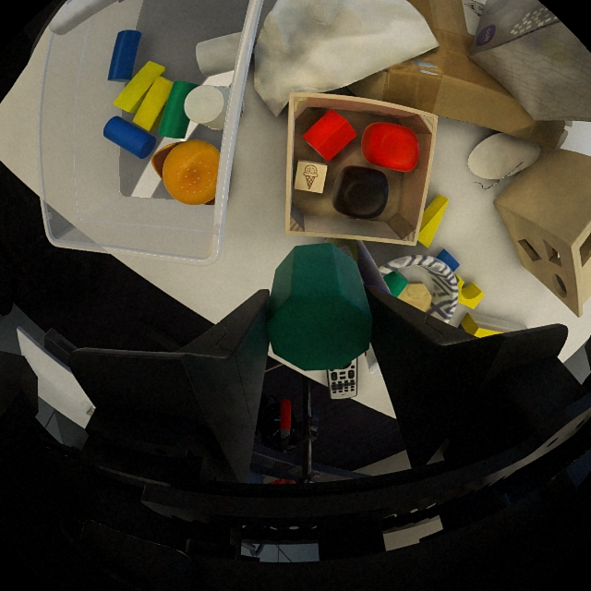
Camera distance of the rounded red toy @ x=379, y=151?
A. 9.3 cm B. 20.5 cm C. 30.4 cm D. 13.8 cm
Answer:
B.
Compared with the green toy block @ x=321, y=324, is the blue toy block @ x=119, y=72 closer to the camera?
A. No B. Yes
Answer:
A.
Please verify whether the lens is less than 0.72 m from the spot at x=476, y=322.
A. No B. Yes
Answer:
B.
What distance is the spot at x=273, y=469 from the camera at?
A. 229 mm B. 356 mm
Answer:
B.
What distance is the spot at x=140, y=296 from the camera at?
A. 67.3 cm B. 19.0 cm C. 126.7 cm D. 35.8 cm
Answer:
C.
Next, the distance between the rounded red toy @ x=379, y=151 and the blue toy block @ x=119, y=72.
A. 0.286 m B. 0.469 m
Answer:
A.
